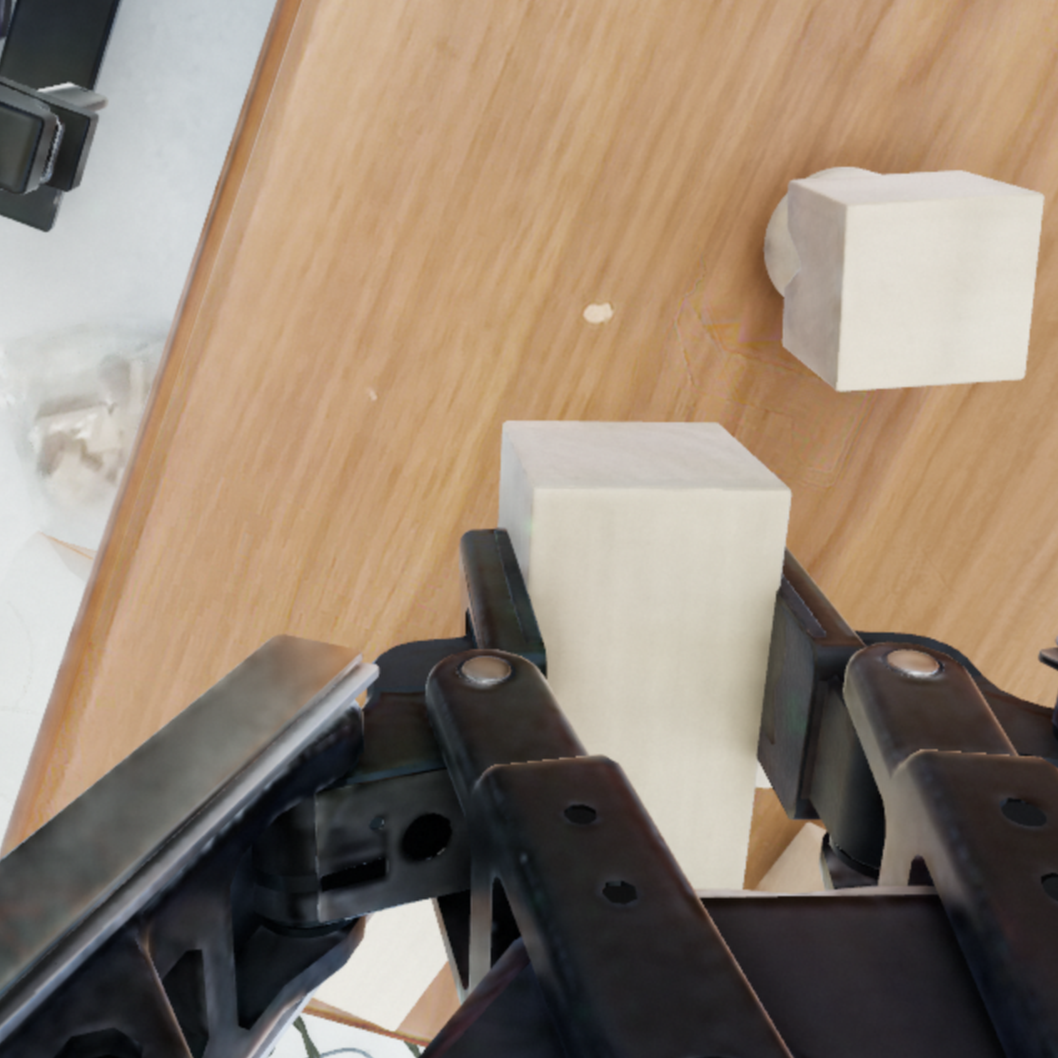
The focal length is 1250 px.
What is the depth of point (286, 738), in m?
0.11
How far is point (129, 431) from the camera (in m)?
1.00
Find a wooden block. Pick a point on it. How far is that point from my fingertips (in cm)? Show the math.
Where the fingertips would meet: at (611, 592), depth ~ 17.0 cm
Wooden block: at (925, 244), depth ~ 19.0 cm
Ahead = object depth - fingertip depth = 19.0 - 17.0 = 2.0 cm
Right of the fingertips ~ 5.1 cm
Down from the fingertips ~ -5.1 cm
Straight-line distance = sqrt(ahead**2 + right**2 + down**2) = sqrt(2.0**2 + 5.1**2 + (-5.1)**2) = 7.5 cm
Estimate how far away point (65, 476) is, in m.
1.02
